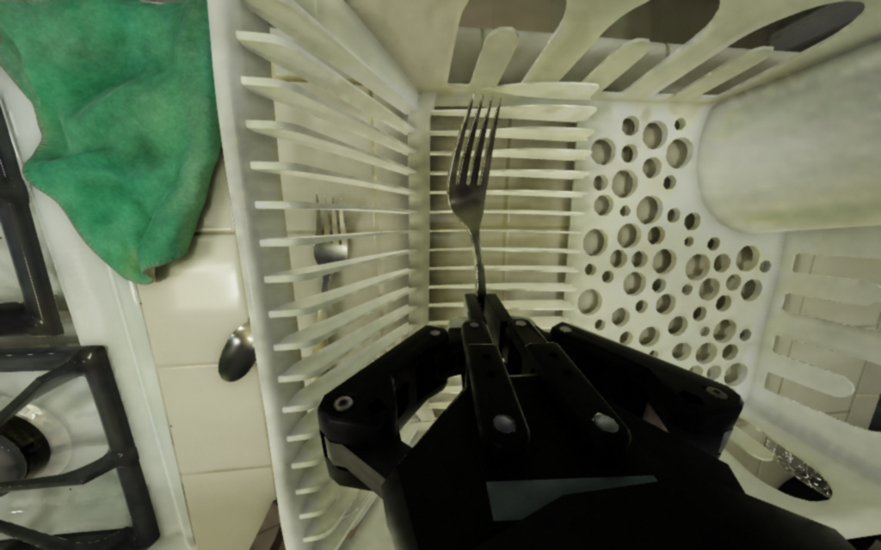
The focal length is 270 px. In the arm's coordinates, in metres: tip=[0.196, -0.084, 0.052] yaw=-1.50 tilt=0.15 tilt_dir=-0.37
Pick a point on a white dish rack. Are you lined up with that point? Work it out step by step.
White dish rack: pixel (802, 125)
Going straight down, the gripper lands at: (463, 287)
Offset right in the image ≈ 0.207 m
Offset up in the image ≈ 0.114 m
Image right, in the arm's axes = (cos(yaw), sin(yaw)) = (cos(-1.50), sin(-1.50)) = (0.071, -0.997)
Image up, in the arm's axes = (-sin(yaw), cos(yaw)) = (0.997, 0.071)
Move = offset right * image right + offset up * image up = 0.207 * (0.071, -0.997) + 0.114 * (0.997, 0.071) = (0.128, -0.198) m
Target = tip + move = (0.196, -0.084) + (0.128, -0.198) = (0.324, -0.282) m
Length of the move = sqrt(0.128^2 + (-0.198)^2) = 0.236 m
Lined up (within 0.02 m)? 0.236 >= 0.02, so no
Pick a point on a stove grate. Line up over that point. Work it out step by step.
Stove grate: pixel (29, 359)
Going straight down, the gripper lands at: (463, 287)
Offset right in the image ≈ -0.354 m
Offset up in the image ≈ -0.058 m
Image right, in the arm's axes = (cos(yaw), sin(yaw)) = (cos(-1.50), sin(-1.50)) = (0.071, -0.997)
Image up, in the arm's axes = (-sin(yaw), cos(yaw)) = (0.997, 0.071)
Move = offset right * image right + offset up * image up = -0.354 * (0.071, -0.997) + (-0.058) * (0.997, 0.071) = (-0.083, 0.349) m
Target = tip + move = (0.196, -0.084) + (-0.083, 0.349) = (0.113, 0.265) m
Length of the move = sqrt((-0.083)^2 + 0.349^2) = 0.359 m
Lined up to begin with (within 0.02 m)? 0.359 >= 0.02, so no
